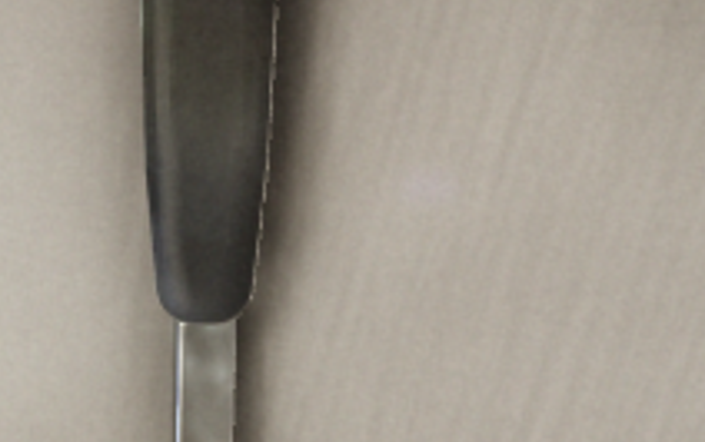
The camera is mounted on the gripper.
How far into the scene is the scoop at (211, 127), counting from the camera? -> 6.1 inches
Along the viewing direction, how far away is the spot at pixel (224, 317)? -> 6.5 inches
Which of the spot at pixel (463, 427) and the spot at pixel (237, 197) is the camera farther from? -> The spot at pixel (463, 427)
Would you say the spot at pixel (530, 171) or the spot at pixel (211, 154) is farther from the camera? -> The spot at pixel (530, 171)
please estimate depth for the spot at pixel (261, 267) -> 7.1 inches
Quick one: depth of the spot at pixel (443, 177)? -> 7.1 inches
